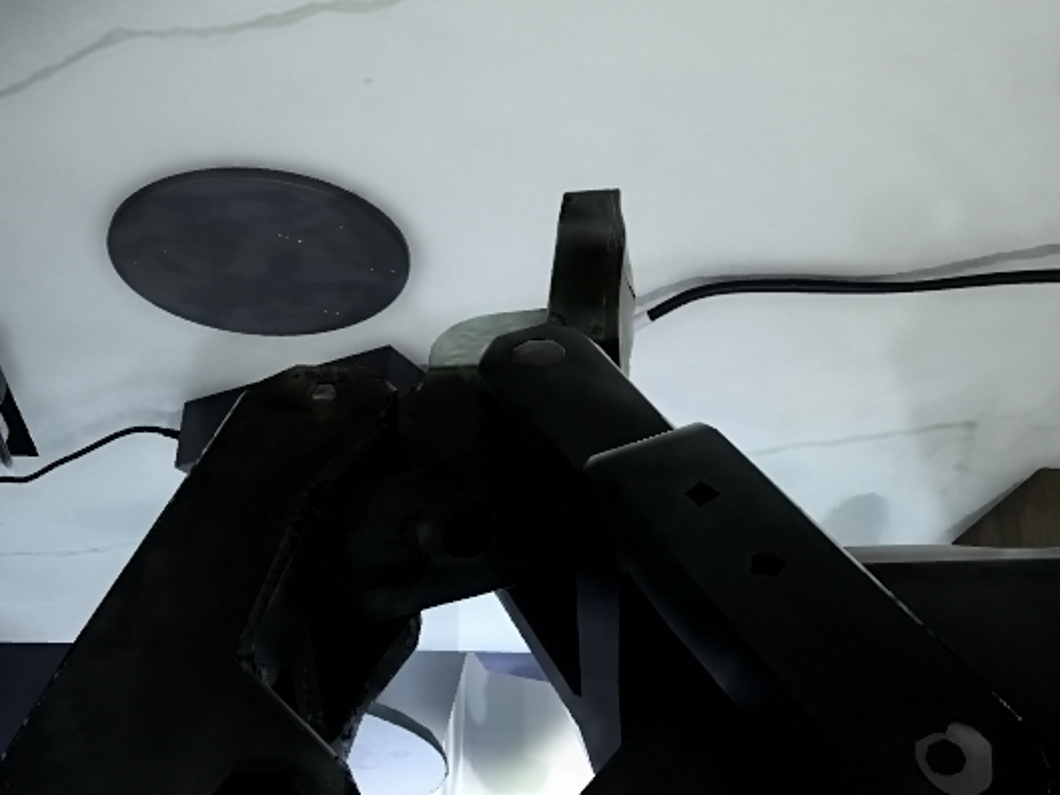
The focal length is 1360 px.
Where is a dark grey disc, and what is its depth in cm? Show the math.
Position in the image: (257, 275)
Edge pixels: (106, 241), (410, 261)
Apparent size = √((410 − 106)² + (261 − 241)²) = 305 px
Physical size ≈ 11.2 cm
Distance = focal length × physical size / apparent size = 1360 × 11.2 / 305 = 49.9 cm
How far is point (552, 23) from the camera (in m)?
0.420
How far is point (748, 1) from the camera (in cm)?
41.5
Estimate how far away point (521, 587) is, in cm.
12.9
